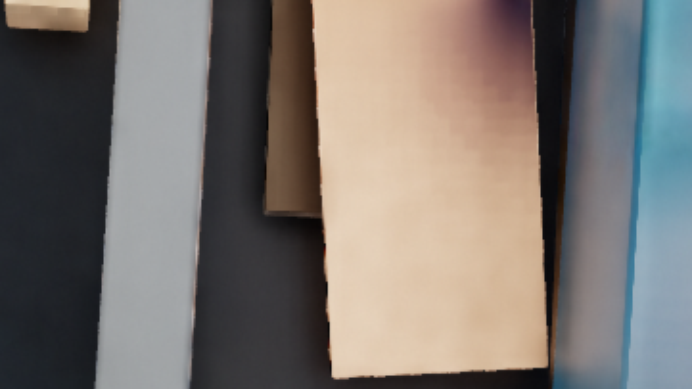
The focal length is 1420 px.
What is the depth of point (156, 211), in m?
0.390
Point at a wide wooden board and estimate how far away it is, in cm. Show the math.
Position in the image: (459, 68)
Edges: (322, 189), (540, 179)
Span in pixels = sqrt((540 - 322)^2 + (189 - 179)^2) = 218 px
True span: about 6.1 cm
Depth = focal length * true span / span in pixels = 1420 * 6.1 / 218 = 39.7 cm
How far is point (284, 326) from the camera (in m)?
0.421
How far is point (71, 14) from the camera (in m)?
0.398
